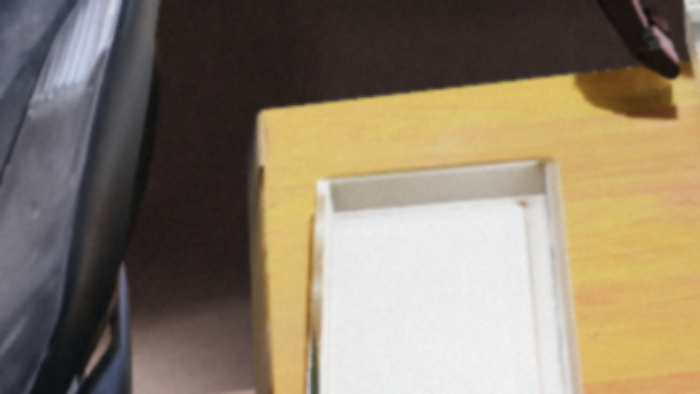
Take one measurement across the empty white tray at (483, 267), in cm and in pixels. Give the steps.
True span ≈ 19.0 cm
Opposite edges: (308, 368), (578, 345)
Span in pixels = √((578 - 308)² + (368 - 345)²) = 271 px
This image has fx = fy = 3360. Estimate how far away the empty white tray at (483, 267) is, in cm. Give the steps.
Distance = focal length · true span / span in pixels = 3360 · 19.0 / 271 = 235.6 cm
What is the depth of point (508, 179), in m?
2.612
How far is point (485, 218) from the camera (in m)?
2.596
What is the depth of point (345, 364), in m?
2.438
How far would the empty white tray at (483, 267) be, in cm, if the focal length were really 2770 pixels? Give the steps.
Distance = focal length · true span / span in pixels = 2770 · 19.0 / 271 = 194.2 cm
